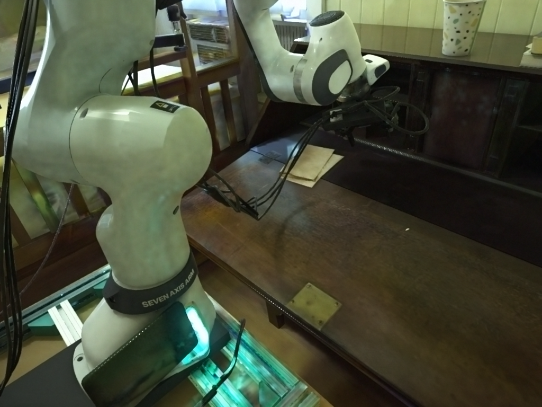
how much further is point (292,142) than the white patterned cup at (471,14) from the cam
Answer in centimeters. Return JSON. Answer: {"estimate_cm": 35.4}
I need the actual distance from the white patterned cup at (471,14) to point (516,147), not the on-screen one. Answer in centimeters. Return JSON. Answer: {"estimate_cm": 31.9}
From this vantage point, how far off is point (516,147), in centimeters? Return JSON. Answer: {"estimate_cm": 87.9}
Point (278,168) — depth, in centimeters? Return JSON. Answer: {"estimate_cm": 102.8}
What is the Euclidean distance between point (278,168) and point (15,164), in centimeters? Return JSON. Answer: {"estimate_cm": 82.4}
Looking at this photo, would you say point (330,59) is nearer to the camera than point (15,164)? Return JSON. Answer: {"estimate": true}
